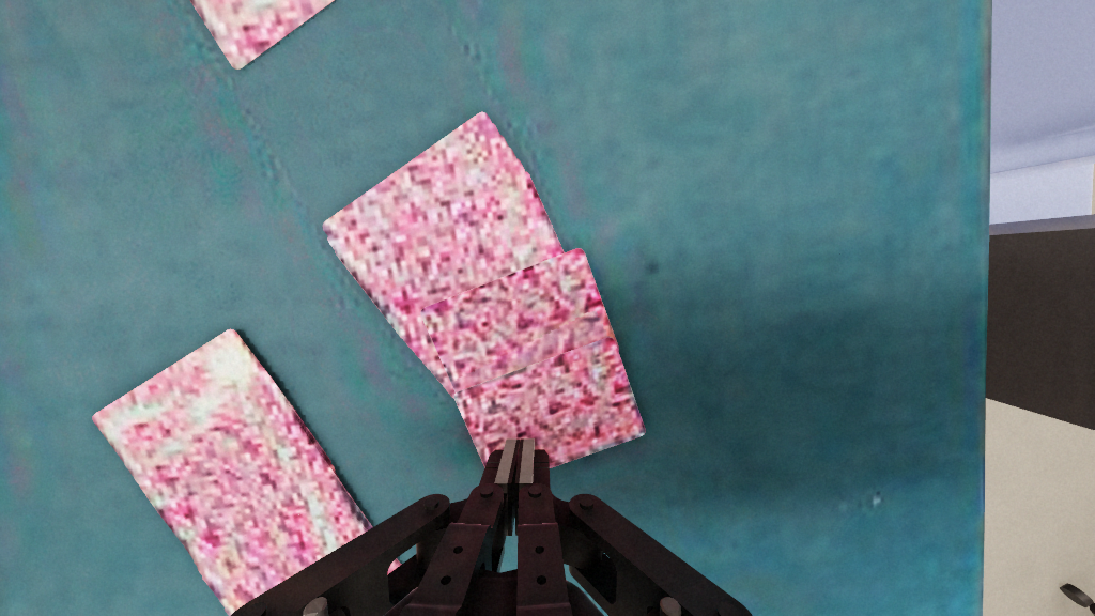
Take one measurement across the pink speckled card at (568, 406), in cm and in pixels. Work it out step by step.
True size ≈ 8.6 cm
Edge pixels: (472, 440), (629, 385)
Size in pixels = √((629 − 472)² + (440 − 385)²) = 166 px
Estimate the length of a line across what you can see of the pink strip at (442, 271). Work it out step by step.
True size ≈ 9.6 cm
Edge pixels: (383, 314), (540, 201)
Size in pixels = √((540 − 383)² + (314 − 201)²) = 193 px
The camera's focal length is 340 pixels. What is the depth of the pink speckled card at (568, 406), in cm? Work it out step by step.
Distance = focal length × true size ÷ size in pixels = 340 × 8.6 ÷ 166 = 17.6 cm
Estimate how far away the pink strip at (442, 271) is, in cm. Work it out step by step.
Distance = focal length × true size ÷ size in pixels = 340 × 9.6 ÷ 193 = 16.9 cm
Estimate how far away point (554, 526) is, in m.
0.101
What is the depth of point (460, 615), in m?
0.076
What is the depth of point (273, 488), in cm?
17.8
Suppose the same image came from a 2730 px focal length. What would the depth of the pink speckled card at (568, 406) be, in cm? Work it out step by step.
Distance = focal length × true size ÷ size in pixels = 2730 × 8.6 ÷ 166 = 141.4 cm
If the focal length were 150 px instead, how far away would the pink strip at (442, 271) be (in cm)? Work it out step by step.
Distance = focal length × true size ÷ size in pixels = 150 × 9.6 ÷ 193 = 7.5 cm
